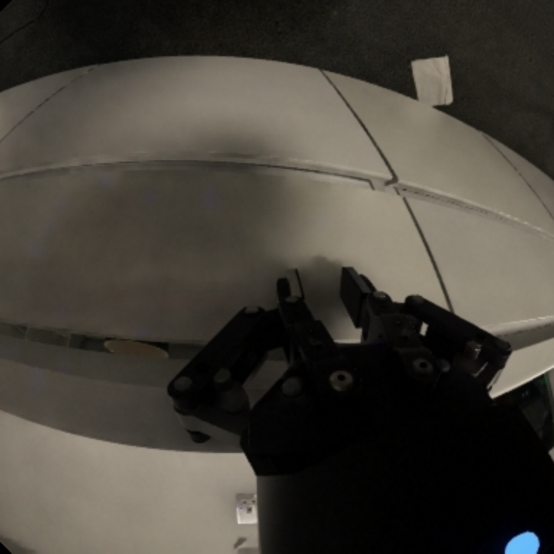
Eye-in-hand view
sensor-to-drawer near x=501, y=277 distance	23.8cm
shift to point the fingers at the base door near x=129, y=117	left: 21.5cm / up: 15.3cm
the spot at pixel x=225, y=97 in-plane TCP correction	left: 9.3cm / up: 18.0cm
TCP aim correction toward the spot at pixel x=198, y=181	left: 9.2cm / up: 6.0cm
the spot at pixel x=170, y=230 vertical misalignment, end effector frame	up: 2.8cm
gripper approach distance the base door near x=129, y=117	19.4cm
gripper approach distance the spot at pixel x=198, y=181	8.7cm
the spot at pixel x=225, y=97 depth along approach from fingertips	27.1cm
